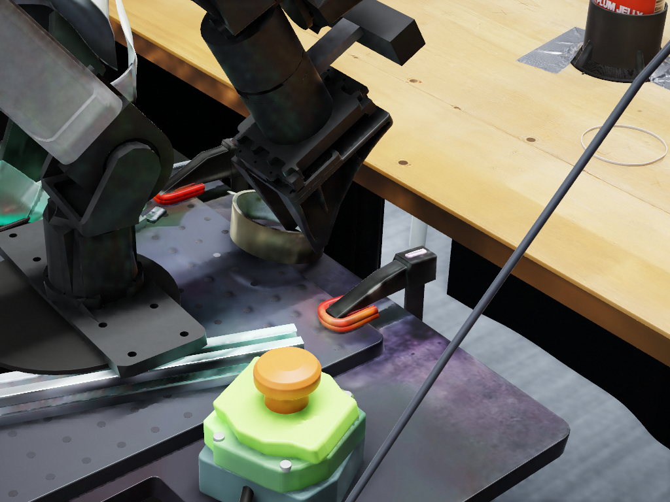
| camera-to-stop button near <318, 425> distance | 30.9 in |
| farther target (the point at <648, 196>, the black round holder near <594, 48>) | The black round holder near <594, 48> |
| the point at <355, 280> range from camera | 40.6 in |
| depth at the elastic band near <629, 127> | 48.7 in |
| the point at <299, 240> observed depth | 40.2 in |
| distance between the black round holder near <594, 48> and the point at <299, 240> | 18.8 in |
